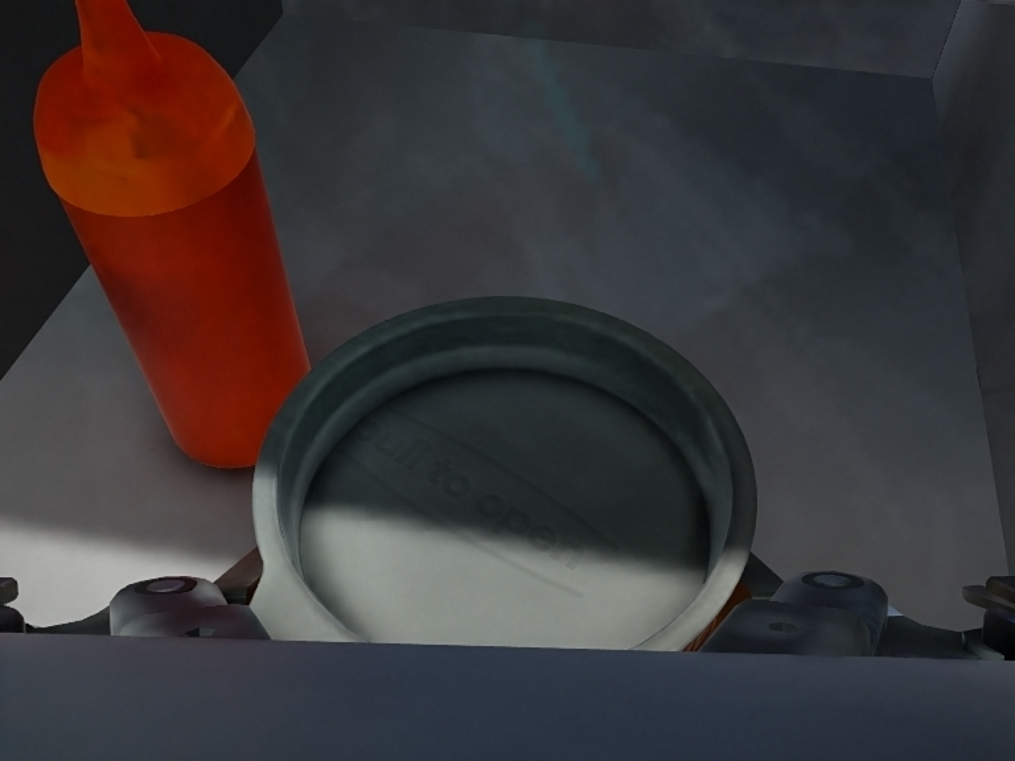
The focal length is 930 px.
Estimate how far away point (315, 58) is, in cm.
33.2
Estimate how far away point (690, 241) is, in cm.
26.4
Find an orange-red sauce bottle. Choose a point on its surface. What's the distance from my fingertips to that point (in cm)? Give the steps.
Where the fingertips would meet: pixel (505, 587), depth ≈ 15.6 cm
Orange-red sauce bottle: pixel (242, 354), depth ≈ 18.3 cm
Ahead = object depth - fingertip depth = 18.3 - 15.6 = 2.7 cm
Right of the fingertips ≈ -5.2 cm
Down from the fingertips ≈ -4.0 cm
Distance = √(ahead² + right² + down²) = √(2.7² + (-5.2)² + (-4.0)²) = 7.1 cm
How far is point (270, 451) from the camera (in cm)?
12.3
